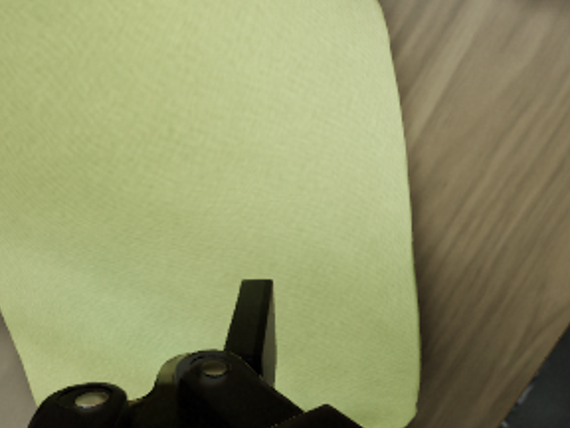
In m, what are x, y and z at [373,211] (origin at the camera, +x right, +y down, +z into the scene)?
(0.037, -0.001, 0.292)

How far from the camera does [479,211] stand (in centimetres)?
29.8

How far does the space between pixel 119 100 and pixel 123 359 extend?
118 millimetres

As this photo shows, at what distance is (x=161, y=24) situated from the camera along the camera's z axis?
0.884 ft

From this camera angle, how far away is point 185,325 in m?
0.311

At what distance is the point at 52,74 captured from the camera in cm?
27.5

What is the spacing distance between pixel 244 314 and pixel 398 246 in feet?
0.553

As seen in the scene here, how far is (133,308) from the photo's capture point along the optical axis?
1.013 feet

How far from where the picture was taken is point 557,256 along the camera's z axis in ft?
0.999

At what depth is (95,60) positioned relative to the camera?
27.4cm

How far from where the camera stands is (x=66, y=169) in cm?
28.8

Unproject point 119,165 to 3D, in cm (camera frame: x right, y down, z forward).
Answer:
(-6.8, -2.0, 28.7)

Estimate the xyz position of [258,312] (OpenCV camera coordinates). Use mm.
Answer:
(-5, 19, 135)

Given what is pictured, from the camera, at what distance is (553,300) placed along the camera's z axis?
311 mm
